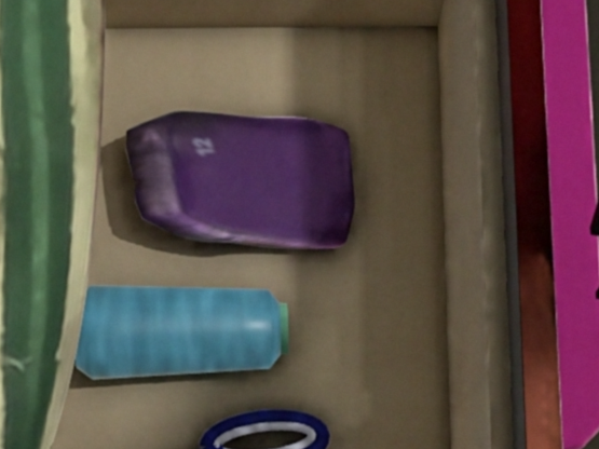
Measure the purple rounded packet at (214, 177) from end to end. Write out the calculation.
Physical span ≈ 12.7 cm
Opposite edges: (131, 173), (353, 186)
Span in pixels = √((353 - 131)² + (186 - 173)²) = 222 px
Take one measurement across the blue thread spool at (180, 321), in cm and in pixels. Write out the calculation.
Physical span ≈ 4.8 cm
Opposite edges: (180, 287), (180, 374)
Span in pixels = 374 - 287 = 87 px
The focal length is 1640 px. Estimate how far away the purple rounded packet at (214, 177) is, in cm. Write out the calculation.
Depth = focal length · physical span / span in pixels = 1640 · 12.7 / 222 = 93.8 cm
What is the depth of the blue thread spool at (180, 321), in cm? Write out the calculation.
Depth = focal length · physical span / span in pixels = 1640 · 4.8 / 87 = 90.5 cm
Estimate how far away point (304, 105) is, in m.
0.963
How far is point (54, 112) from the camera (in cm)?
67.2
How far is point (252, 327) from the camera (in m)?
0.884
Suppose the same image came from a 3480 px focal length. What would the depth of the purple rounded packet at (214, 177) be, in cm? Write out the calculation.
Depth = focal length · physical span / span in pixels = 3480 · 12.7 / 222 = 199.1 cm
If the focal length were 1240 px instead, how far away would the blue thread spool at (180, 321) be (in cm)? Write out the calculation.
Depth = focal length · physical span / span in pixels = 1240 · 4.8 / 87 = 68.4 cm
